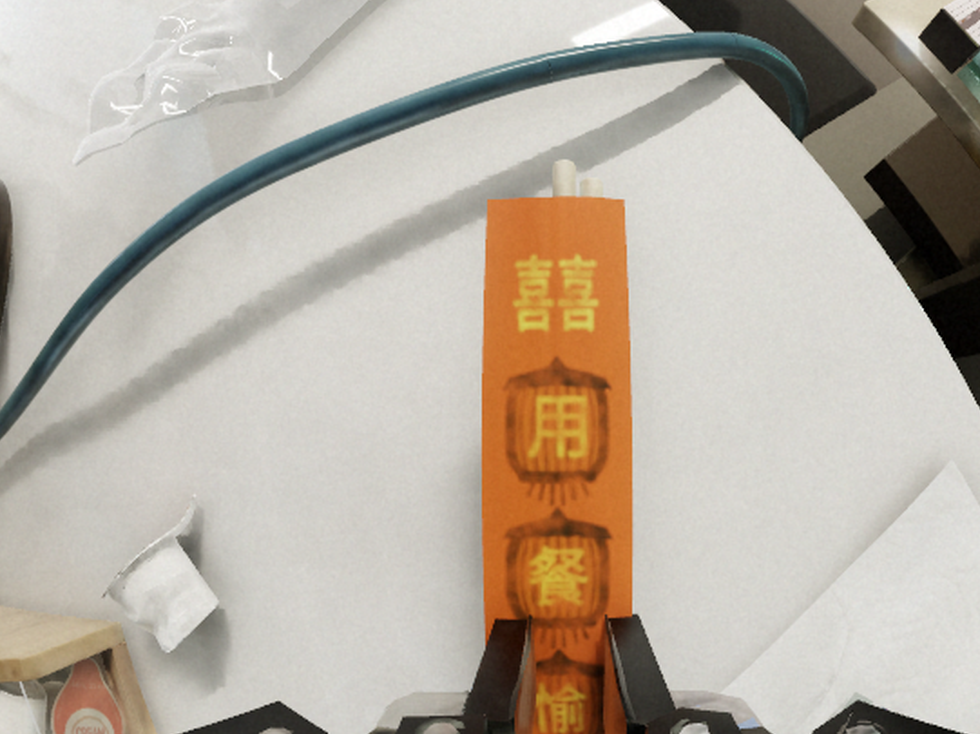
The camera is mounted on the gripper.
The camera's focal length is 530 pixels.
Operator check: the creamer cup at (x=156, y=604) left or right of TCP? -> left
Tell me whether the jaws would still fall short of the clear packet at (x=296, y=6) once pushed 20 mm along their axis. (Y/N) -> Y
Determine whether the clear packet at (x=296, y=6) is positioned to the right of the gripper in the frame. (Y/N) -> N
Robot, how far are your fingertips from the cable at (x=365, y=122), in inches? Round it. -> about 5 in
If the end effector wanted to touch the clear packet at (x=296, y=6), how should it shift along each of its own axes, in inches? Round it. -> 4 in to the left / 8 in up / 2 in forward
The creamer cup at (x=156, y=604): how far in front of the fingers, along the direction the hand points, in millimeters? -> about 16 mm
